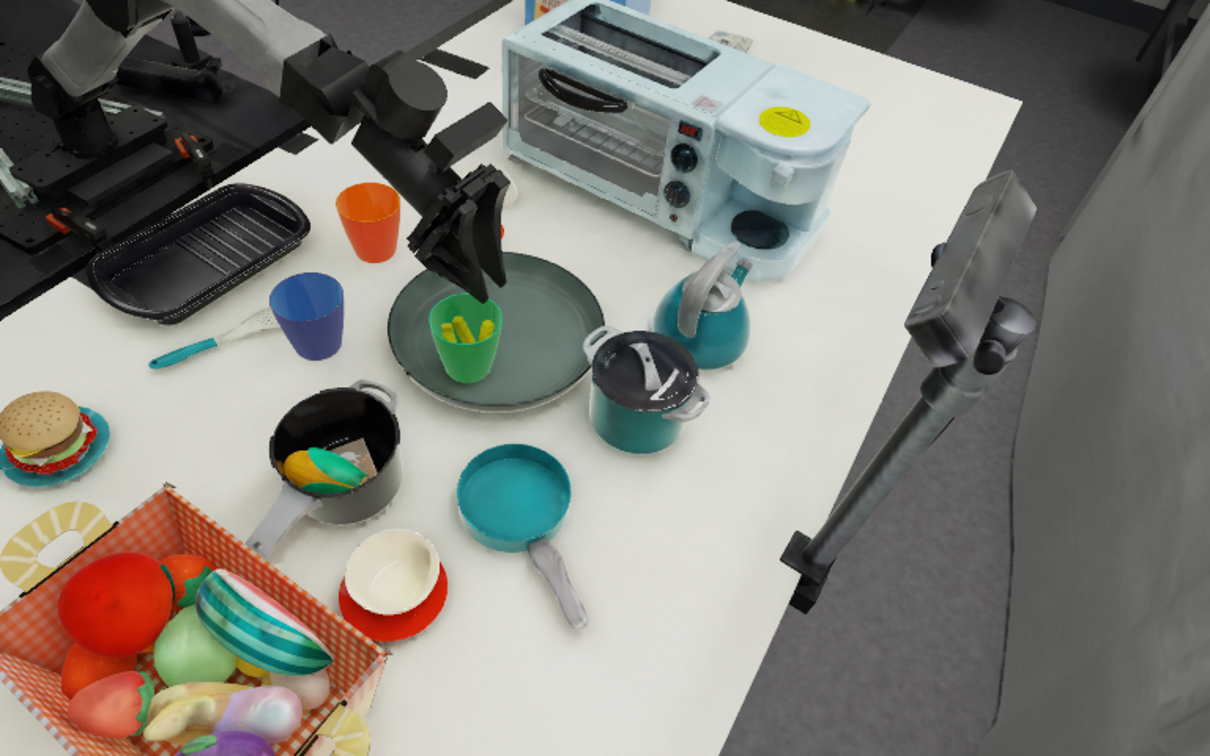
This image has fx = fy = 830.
Question: Could you estimate how far the teal kettle at <671, 315> is from the camera (millimetres)?
Answer: 967 mm

Question: What's the overall length of the black tray (millimetres)?
Answer: 255 mm

